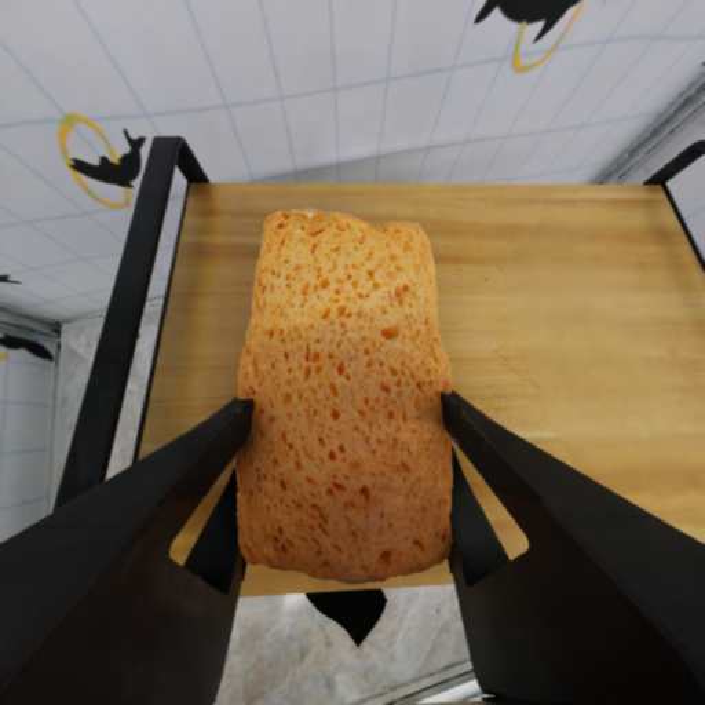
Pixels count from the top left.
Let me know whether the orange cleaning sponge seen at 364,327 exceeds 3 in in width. Nope
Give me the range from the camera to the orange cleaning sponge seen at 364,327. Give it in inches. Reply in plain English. About 3 in.
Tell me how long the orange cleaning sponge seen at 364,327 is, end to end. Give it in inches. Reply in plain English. Around 4 in, longest side.
